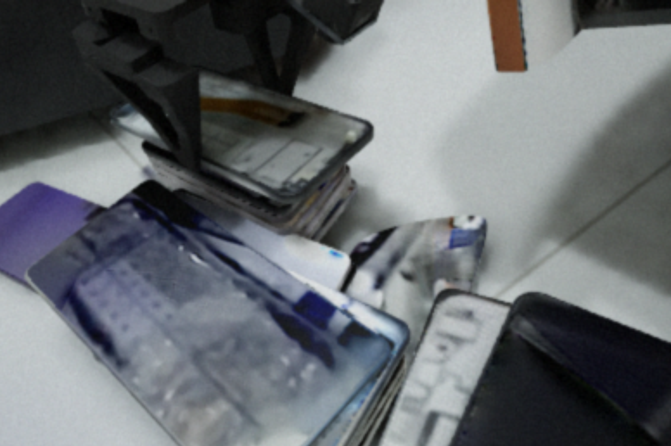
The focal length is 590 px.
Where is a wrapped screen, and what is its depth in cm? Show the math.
Location: (217, 355)
Opposite edges: (133, 395), (269, 259)
Span in the image = √((269 − 133)² + (395 − 259)²) = 192 px
Real span ≈ 8.7 cm
Depth = focal length × real span / span in the image = 590 × 8.7 / 192 = 26.7 cm
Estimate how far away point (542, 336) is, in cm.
18.6
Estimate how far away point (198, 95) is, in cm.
28.0
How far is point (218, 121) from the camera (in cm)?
35.3
